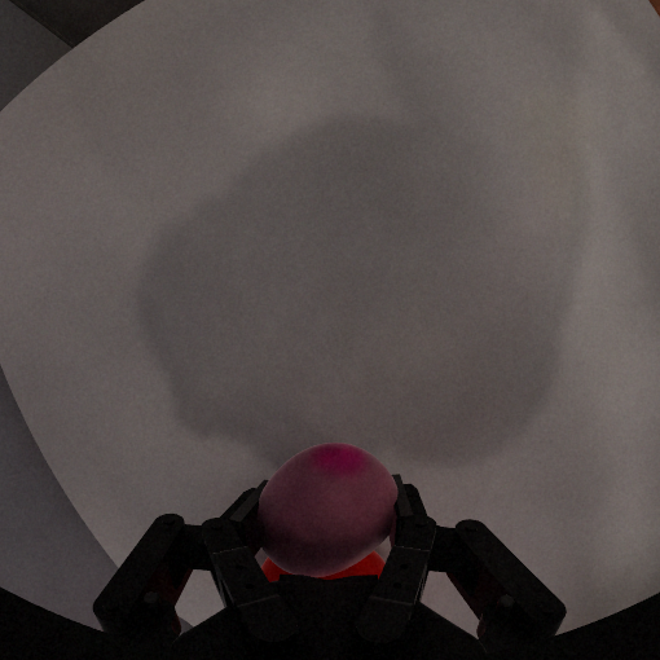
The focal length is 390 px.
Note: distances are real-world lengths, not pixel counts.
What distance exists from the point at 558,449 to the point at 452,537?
13.5 centimetres

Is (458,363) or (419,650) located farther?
(458,363)

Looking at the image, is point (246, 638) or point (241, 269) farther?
point (241, 269)

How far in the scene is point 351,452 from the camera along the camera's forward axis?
147 millimetres

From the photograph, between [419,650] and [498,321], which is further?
[498,321]

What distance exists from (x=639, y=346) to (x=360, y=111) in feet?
0.768

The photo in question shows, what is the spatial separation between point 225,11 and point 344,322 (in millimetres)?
209

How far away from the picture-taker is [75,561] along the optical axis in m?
0.211

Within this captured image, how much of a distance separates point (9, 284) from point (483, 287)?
31.5 cm

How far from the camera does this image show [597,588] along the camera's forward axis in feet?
0.779

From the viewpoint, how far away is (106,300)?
20.8 centimetres

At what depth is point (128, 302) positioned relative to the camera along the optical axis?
0.208 metres

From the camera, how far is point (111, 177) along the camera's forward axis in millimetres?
196

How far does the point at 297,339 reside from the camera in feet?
0.681

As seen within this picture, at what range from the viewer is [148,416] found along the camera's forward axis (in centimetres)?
21.9

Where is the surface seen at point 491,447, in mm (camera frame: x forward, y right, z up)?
(215, 97, -73)

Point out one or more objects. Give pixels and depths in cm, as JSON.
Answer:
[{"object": "pink peach", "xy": [334, 518], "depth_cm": 12.9}]

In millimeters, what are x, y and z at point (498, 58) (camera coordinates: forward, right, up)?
(176, 103, 162)
